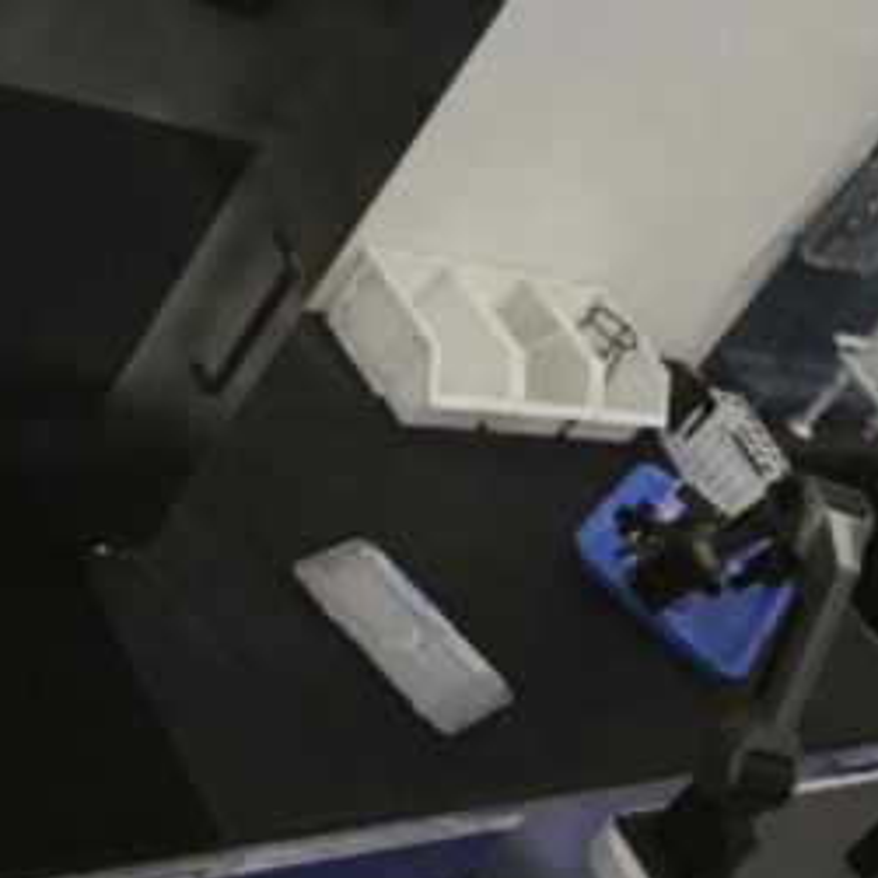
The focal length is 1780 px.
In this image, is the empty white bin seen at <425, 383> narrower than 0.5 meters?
Yes.

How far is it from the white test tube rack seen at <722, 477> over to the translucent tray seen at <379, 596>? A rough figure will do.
0.8 meters.

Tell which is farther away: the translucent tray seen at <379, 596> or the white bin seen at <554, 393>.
The white bin.

